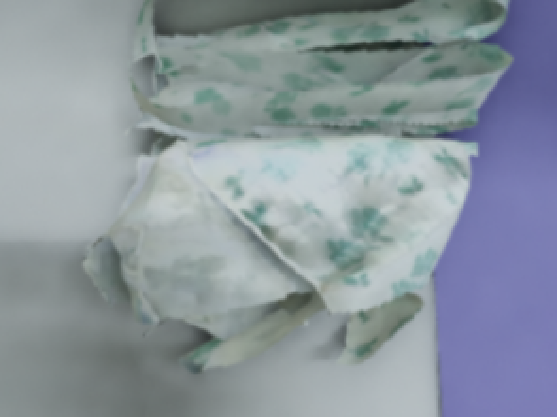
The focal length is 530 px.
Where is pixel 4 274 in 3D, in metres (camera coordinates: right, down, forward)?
(-0.132, 0.033, 0.275)

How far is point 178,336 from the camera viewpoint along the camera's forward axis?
26.6 centimetres

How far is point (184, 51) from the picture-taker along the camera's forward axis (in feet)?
0.737

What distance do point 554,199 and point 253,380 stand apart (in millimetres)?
170

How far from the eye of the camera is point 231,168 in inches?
7.66

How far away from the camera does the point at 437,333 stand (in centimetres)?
25.0

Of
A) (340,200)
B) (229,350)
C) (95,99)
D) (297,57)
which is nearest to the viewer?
(340,200)

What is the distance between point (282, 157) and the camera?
0.193 meters

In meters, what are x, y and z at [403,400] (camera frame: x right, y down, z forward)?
(0.063, 0.096, 0.255)

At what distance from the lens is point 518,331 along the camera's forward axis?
0.243 m

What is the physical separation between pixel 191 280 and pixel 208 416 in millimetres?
117

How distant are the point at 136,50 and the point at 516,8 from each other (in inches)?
6.62

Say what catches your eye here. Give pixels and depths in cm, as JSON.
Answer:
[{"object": "green patterned cloth", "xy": [318, 161], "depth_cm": 19.4}]

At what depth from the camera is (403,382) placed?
0.833 feet

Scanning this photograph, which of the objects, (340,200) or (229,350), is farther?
(229,350)

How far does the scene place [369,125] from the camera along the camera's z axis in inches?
8.59

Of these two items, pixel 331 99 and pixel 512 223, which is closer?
pixel 331 99

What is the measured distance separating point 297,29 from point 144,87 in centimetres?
7.8
